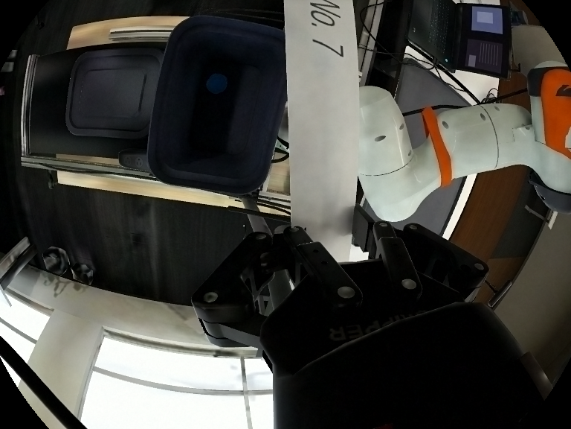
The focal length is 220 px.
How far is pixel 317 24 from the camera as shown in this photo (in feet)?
0.286

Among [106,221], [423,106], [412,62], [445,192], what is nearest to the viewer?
[412,62]

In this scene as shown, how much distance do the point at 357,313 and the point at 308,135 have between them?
86 mm

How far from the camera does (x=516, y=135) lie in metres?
0.175

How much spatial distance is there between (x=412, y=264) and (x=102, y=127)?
2.674 ft

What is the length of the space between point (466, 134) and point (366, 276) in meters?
0.298

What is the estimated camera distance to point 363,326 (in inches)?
2.42

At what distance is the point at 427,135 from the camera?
0.333 m

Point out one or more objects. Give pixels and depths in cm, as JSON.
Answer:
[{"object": "black laptop", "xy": [461, 37], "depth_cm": 49.3}, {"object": "tote box", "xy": [183, 124], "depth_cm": 52.9}, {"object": "long white block", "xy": [329, 220], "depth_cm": 14.1}]

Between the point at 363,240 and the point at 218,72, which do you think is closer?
the point at 363,240

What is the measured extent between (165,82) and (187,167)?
0.704 ft

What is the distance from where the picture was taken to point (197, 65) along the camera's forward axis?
0.475m

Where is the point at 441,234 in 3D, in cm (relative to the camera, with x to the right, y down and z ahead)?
(87.1, 11.0, 101.3)

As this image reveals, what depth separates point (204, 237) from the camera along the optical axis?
1.581 meters

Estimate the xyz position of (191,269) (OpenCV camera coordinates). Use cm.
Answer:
(-78.6, 45.6, 168.4)

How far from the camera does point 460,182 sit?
0.898m

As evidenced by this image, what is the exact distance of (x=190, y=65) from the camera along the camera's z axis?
436mm

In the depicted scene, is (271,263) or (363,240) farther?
(363,240)
